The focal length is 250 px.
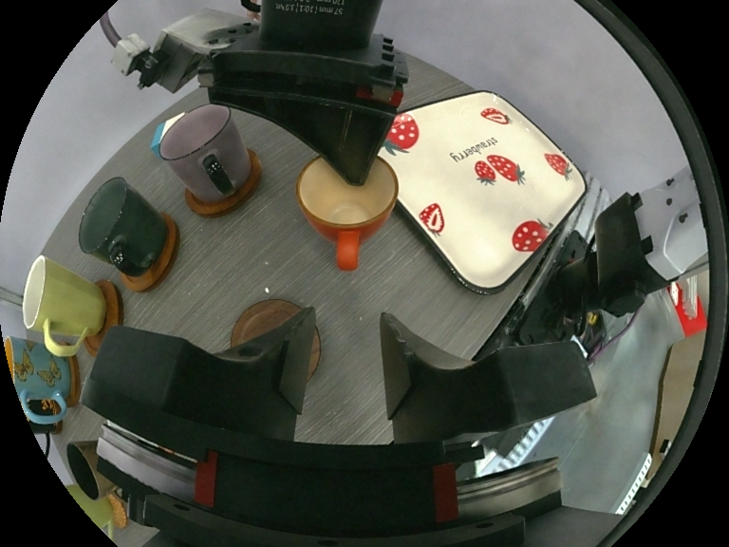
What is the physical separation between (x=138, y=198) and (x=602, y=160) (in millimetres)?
720

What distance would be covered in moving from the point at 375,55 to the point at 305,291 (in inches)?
8.08

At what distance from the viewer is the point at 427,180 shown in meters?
0.286

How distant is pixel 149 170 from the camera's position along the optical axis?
28.9 cm

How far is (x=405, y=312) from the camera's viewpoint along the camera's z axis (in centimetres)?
24.0

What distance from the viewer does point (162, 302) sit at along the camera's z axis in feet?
0.751

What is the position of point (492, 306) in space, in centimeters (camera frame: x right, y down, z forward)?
(13.6, 3.5, 24.5)

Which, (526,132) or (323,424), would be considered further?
(526,132)

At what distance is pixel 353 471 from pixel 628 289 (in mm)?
234

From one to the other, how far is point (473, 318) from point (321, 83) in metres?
0.238

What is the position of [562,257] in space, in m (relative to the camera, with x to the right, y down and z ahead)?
(0.250, -0.020, 0.252)

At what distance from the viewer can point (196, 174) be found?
0.662 feet

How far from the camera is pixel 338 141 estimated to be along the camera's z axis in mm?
144

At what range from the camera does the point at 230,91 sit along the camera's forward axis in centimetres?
8.9

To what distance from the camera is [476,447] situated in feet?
0.203

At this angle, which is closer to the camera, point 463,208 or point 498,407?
point 498,407

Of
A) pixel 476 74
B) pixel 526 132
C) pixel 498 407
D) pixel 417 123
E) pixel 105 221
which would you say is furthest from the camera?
pixel 476 74
